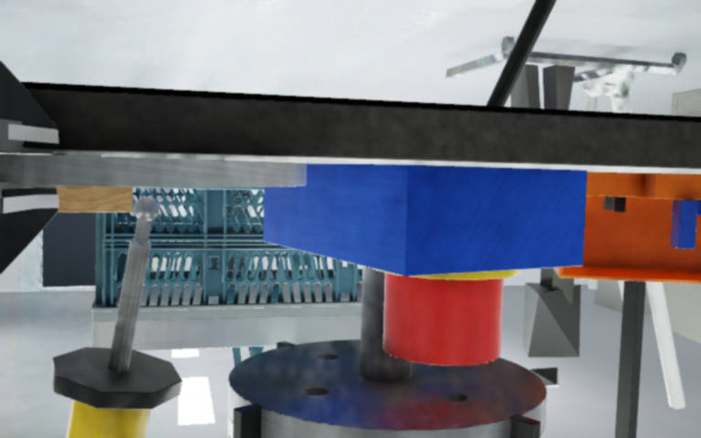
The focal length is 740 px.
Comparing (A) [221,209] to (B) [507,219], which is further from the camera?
(A) [221,209]

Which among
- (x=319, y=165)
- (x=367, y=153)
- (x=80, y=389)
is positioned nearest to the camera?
(x=80, y=389)

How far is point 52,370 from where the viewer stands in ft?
0.591

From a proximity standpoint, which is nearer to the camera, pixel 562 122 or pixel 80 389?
pixel 80 389

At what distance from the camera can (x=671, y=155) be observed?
217mm

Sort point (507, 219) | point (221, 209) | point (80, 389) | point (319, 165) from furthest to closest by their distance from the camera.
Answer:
1. point (221, 209)
2. point (319, 165)
3. point (507, 219)
4. point (80, 389)

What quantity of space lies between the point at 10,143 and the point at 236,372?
0.234 metres

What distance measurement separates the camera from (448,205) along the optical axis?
0.891 feet

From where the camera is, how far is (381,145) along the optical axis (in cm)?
19.4

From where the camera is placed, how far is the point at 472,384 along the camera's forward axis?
1.140 feet

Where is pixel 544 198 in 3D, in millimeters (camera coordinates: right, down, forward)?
(78, -8, 295)

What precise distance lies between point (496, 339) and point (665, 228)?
228mm

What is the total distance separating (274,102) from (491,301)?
0.153 m

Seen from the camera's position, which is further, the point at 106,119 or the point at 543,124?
the point at 543,124

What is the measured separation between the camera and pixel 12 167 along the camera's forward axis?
14.2 cm

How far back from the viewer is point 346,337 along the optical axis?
2.032 ft

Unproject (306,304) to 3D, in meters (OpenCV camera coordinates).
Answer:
(-0.037, 0.070, 0.608)

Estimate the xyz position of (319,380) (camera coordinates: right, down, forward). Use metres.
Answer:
(-0.015, 0.076, 0.347)

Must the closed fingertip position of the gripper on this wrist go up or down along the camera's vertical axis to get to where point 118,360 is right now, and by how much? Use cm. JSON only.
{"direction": "down", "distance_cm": 4.6}

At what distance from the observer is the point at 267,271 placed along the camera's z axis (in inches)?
23.81

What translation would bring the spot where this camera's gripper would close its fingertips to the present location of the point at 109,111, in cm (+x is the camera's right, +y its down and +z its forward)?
(2.0, -1.4, 1.8)

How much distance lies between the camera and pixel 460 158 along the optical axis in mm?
200

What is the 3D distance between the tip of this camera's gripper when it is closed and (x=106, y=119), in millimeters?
29

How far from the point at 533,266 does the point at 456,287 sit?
0.032 metres

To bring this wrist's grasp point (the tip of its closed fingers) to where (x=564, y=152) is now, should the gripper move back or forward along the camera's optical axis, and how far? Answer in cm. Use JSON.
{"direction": "forward", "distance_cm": 5.0}

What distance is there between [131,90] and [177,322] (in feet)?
1.394

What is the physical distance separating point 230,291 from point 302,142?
0.604 meters
